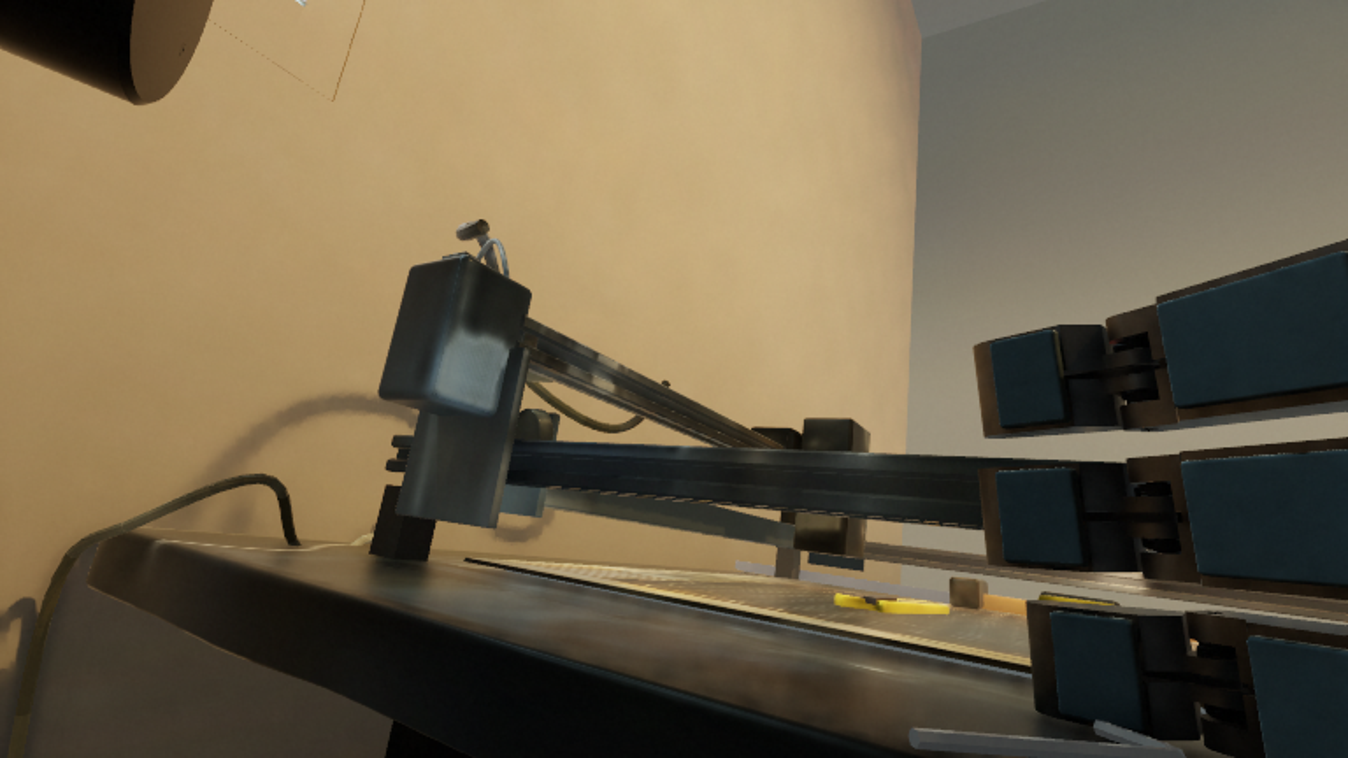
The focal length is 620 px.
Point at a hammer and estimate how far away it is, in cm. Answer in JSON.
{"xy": [969, 597], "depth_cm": 52.2}
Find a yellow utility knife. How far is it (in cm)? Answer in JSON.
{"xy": [901, 606], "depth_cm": 35.4}
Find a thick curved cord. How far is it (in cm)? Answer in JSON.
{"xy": [581, 418], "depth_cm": 47.1}
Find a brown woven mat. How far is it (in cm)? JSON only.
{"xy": [690, 600], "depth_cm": 25.7}
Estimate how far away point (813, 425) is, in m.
0.56
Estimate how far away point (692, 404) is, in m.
0.43
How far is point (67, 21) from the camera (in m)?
0.15
